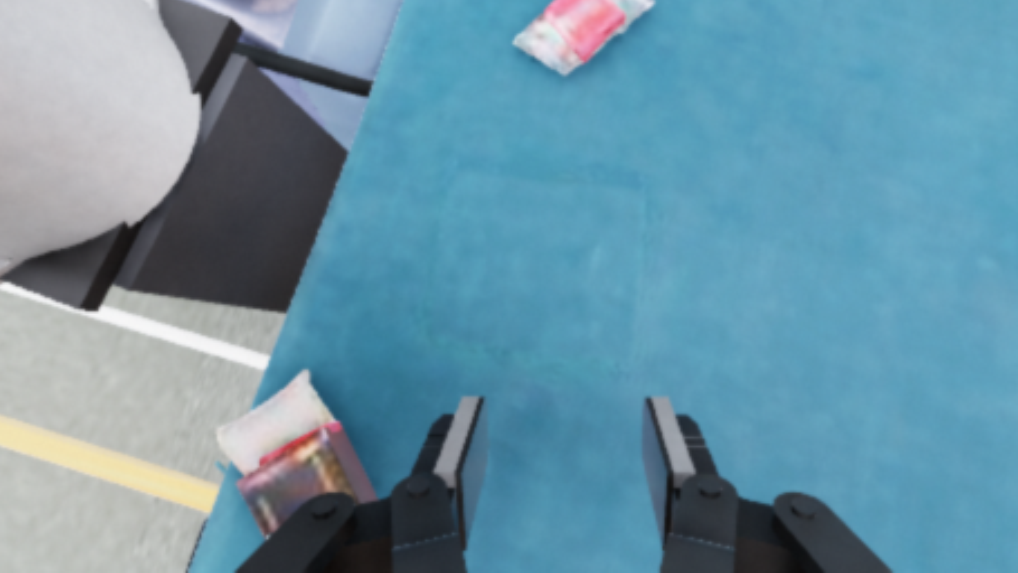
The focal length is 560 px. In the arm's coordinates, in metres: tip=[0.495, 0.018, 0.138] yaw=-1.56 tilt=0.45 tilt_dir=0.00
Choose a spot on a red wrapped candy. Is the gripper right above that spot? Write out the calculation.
Red wrapped candy: at (587, 19)
Where the gripper would land: (565, 400)
Error right in the picture: about 0.012 m
Error up in the picture: about 0.202 m
Picture right, in the arm's axes = (cos(yaw), sin(yaw)) = (cos(-1.56), sin(-1.56)) = (0.011, -1.000)
Picture up, in the arm's axes = (-sin(yaw), cos(yaw)) = (1.000, 0.011)
Move = error right * picture right + error up * picture up = 0.012 * (0.011, -1.000) + 0.202 * (1.000, 0.011) = (0.202, -0.010) m
Goal = tip + move = (0.495, 0.018) + (0.202, -0.010) = (0.697, 0.008) m
Distance to move = sqrt(0.202^2 + (-0.010)^2) = 0.202 m
Lined up (within 0.02 m)? 0.202 >= 0.02, so no
